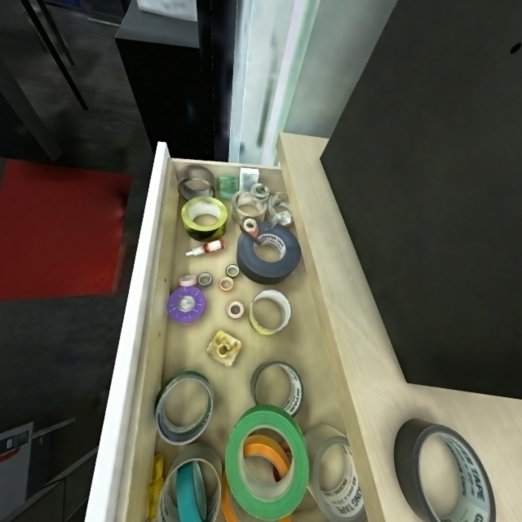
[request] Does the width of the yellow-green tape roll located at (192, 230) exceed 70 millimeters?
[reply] Yes
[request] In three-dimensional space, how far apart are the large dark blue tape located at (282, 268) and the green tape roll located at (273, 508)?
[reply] About 355 millimeters, straight-line.
